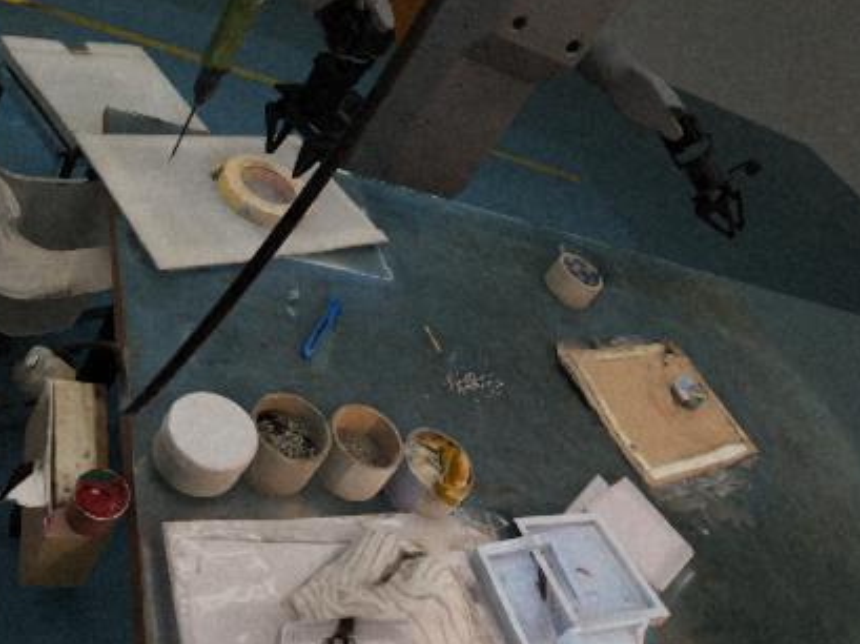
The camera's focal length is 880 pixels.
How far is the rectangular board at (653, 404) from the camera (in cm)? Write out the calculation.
Physical size ≈ 28.8 cm
Opposite edges: (607, 343), (723, 496)
Size in the image = sqrt((723 - 607)^2 + (496 - 343)^2) = 192 px
Depth = focal length * physical size / size in the image = 880 * 28.8 / 192 = 132.0 cm
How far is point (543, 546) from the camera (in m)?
0.945
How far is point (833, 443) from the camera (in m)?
1.599
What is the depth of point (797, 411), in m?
1.624
